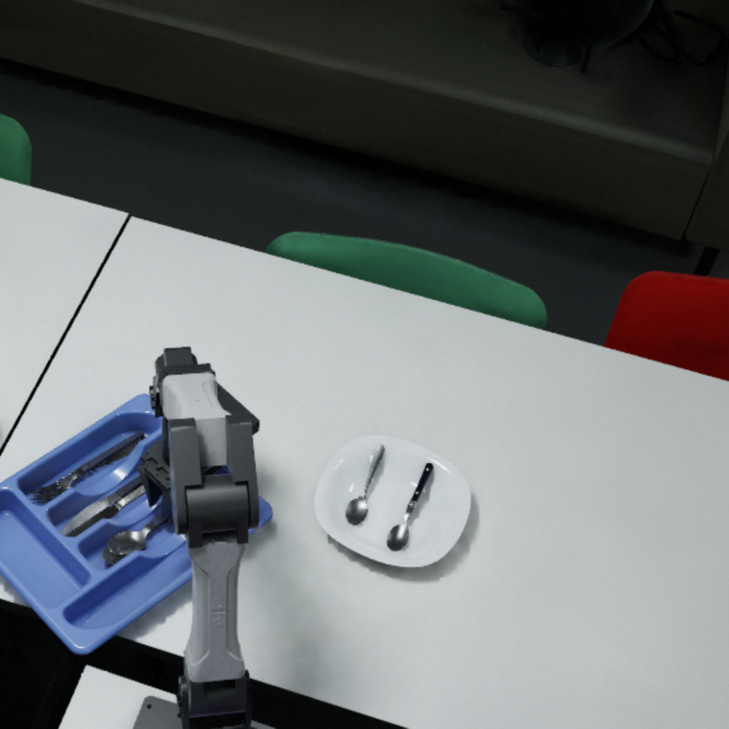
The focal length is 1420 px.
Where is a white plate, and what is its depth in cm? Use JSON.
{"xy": [425, 520], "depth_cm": 202.3}
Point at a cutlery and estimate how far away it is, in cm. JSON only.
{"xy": [138, 538], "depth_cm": 196.1}
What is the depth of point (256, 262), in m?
2.336
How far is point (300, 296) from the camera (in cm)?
229.4
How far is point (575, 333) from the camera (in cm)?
329.2
